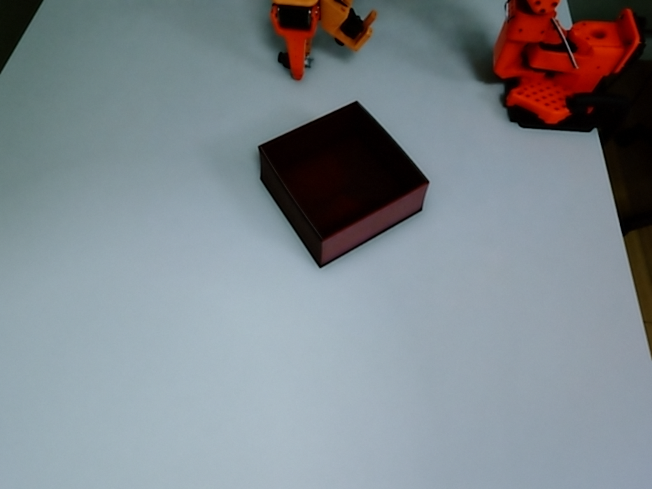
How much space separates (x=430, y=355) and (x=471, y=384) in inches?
1.57

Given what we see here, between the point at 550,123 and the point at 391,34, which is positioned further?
the point at 391,34

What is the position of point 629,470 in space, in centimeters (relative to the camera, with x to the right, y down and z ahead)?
(23.3, 17.3, 33.6)

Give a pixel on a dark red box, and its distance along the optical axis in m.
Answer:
[331, 189], 0.449 m

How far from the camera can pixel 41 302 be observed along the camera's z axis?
1.308 feet

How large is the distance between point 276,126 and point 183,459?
1.111 feet

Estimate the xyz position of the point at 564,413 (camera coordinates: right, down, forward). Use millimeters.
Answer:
(193, 137, 354)

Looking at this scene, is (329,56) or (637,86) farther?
(637,86)

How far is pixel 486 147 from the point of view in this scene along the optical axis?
47.5 cm

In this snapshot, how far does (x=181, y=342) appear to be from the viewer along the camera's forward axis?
1.251ft

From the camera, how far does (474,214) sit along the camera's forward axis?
0.438 metres

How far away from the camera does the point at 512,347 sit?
0.378 meters

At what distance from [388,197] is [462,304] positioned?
0.420 feet

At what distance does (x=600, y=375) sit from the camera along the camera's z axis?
36.7cm

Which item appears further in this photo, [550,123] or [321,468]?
[550,123]

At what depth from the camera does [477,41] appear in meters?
0.550

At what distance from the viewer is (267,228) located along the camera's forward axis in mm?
432

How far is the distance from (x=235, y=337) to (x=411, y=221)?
0.200 meters
